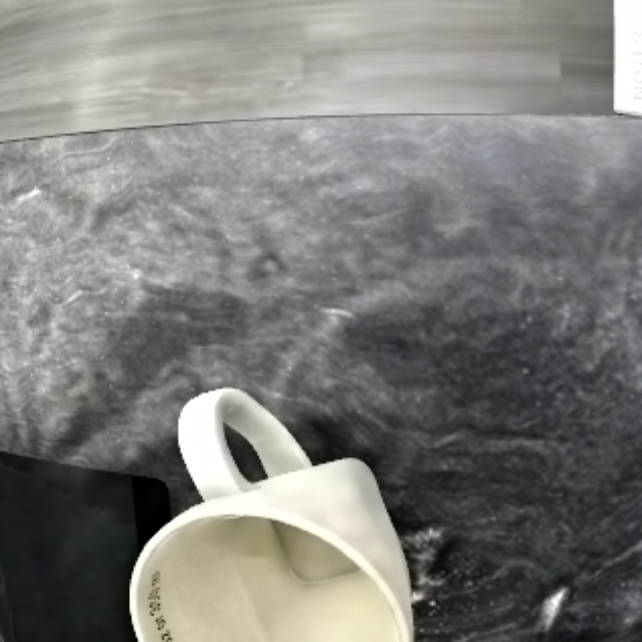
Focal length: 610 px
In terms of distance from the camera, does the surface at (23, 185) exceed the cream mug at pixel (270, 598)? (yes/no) Yes.
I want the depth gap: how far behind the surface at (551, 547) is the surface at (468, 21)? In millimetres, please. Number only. 812
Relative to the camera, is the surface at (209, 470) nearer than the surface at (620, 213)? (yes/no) Yes.
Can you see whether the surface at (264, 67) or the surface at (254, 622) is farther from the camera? surface at (264, 67)
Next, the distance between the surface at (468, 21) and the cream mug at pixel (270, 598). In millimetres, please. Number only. 1125
